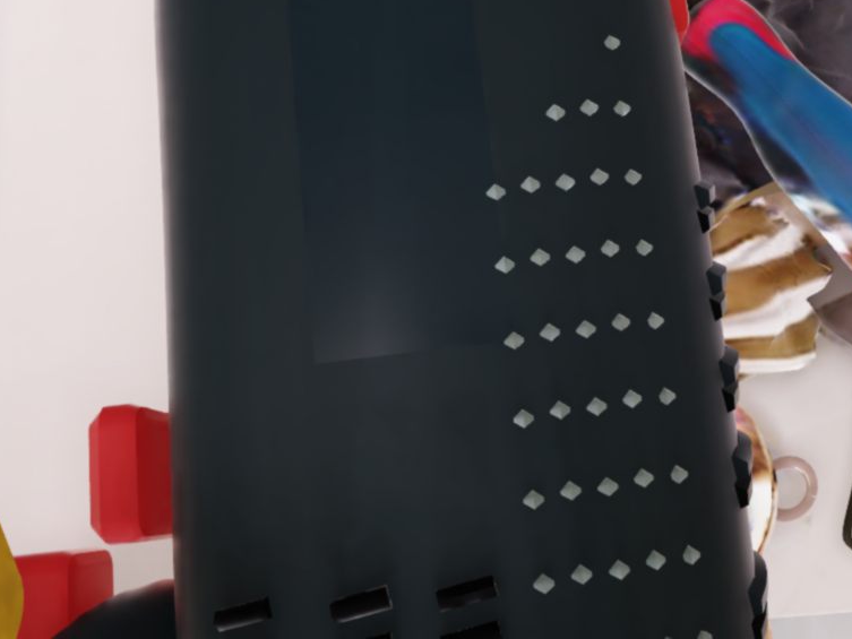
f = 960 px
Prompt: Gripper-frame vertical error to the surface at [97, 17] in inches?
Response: up by 0.9 inches

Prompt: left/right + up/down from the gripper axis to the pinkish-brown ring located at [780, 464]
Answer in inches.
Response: right by 5.2 inches, down by 7.3 inches

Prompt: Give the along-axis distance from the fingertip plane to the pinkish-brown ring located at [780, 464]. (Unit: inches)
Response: about 8.5 inches

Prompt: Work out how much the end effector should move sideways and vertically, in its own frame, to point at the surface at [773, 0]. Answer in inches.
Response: right by 5.4 inches, down by 1.4 inches

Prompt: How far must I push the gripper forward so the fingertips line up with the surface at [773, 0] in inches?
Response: about 13.1 inches

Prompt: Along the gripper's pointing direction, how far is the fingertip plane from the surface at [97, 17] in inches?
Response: about 4.0 inches

